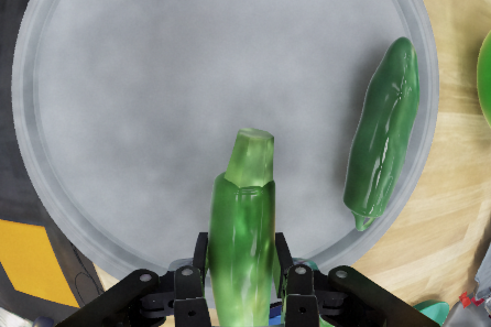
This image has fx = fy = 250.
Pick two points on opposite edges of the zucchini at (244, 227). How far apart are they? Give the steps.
Real size ≈ 3.5 cm
Opposite edges: (208, 227), (275, 227)
Size in the image = 275 - 208 = 67 px
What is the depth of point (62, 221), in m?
0.156
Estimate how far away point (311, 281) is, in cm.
9.1
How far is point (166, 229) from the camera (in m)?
0.170
